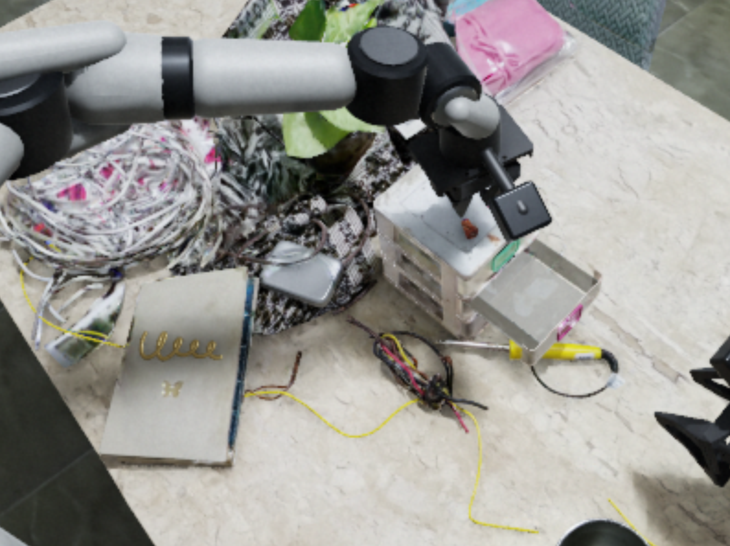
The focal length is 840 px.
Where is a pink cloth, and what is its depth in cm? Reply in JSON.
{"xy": [490, 34], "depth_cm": 120.9}
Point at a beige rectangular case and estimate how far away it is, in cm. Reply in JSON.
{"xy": [170, 403], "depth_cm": 93.2}
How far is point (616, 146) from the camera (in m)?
1.138
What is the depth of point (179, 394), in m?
0.936
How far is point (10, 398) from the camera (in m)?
1.779
